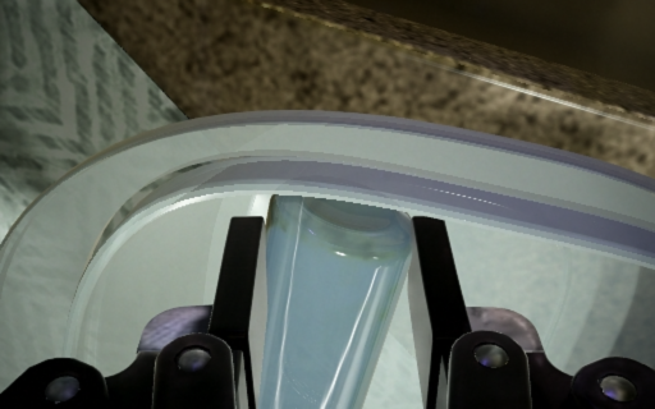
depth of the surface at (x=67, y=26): 199 millimeters
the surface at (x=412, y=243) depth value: 142 millimeters
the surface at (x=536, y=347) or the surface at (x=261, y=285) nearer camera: The surface at (x=536, y=347)
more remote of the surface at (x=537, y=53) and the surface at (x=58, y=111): The surface at (x=537, y=53)
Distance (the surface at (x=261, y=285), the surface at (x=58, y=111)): 112 millimeters
